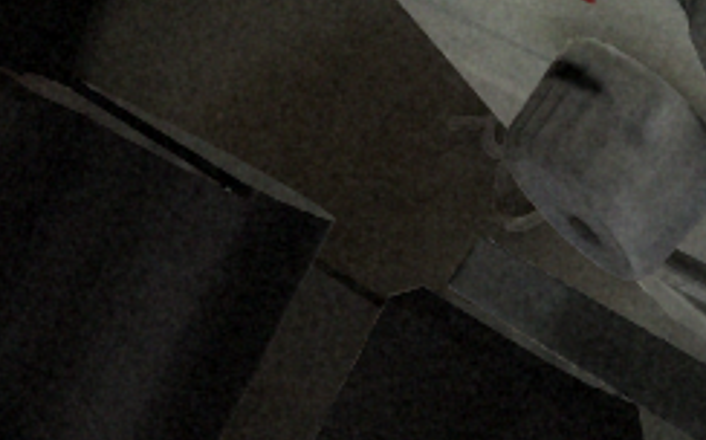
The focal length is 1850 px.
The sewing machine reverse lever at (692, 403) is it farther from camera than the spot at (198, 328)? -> yes
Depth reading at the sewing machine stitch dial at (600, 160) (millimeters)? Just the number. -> 328
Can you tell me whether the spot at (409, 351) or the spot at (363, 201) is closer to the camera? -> spot at (409, 351)
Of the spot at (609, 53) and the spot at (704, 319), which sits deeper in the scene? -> spot at (704, 319)
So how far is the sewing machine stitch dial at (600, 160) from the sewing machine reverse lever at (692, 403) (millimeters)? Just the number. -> 84
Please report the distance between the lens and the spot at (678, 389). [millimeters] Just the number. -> 394
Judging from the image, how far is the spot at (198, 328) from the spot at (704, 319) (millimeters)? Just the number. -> 212
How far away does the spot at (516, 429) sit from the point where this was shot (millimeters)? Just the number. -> 351
